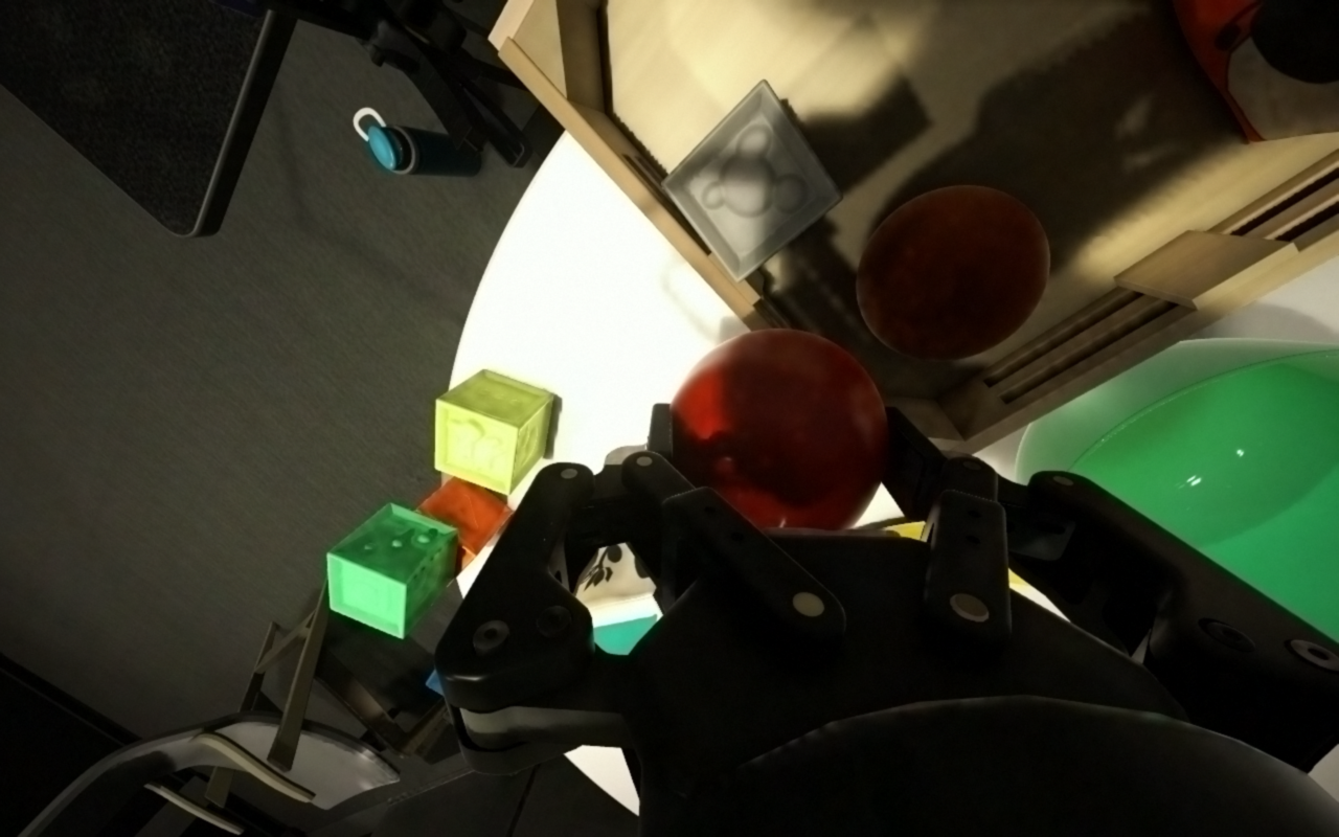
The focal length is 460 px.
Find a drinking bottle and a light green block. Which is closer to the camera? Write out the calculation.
Drinking bottle: pixel (411, 142), depth ≈ 77.7 cm
Light green block: pixel (512, 424), depth ≈ 27.7 cm
Comparison: 27.7 < 77.7
Closer to the camera: light green block
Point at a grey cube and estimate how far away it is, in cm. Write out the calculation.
Pixel: (759, 182)
Edge pixels: (711, 131), (796, 238)
Span in pixels = sqrt((796 - 711)^2 + (238 - 131)^2) = 137 px
Actual span ≈ 5.4 cm
Depth = focal length * actual span / span in pixels = 460 * 5.4 / 137 = 18.1 cm
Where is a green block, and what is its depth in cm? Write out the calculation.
Pixel: (391, 566)
Edge pixels: (336, 545), (444, 589)
Span in pixels = sqrt((444 - 336)^2 + (589 - 545)^2) = 117 px
Actual span ≈ 8.0 cm
Depth = focal length * actual span / span in pixels = 460 * 8.0 / 117 = 31.5 cm
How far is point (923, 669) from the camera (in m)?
0.07
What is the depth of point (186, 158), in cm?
27.9
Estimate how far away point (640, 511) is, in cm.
11.8
